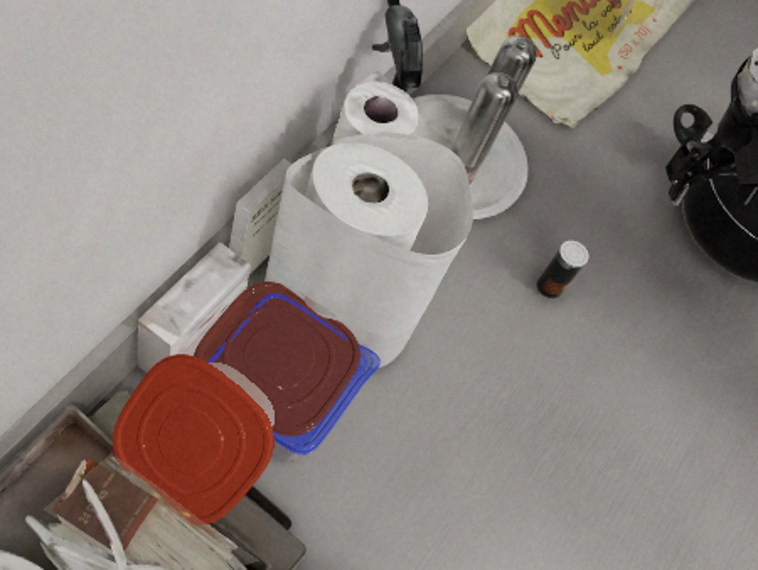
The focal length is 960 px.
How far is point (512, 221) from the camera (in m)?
1.40
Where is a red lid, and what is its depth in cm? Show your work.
Position in the image: (304, 387)
Edges: (230, 303), (334, 403)
Span in pixels = √((334 - 230)² + (403 - 303)²) = 144 px
Actual span ≈ 17.2 cm
Depth = focal length × actual span / span in pixels = 960 × 17.2 / 144 = 114.7 cm
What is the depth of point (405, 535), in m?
1.13
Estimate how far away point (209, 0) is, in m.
0.79
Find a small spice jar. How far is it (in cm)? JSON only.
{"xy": [553, 272], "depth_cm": 129.9}
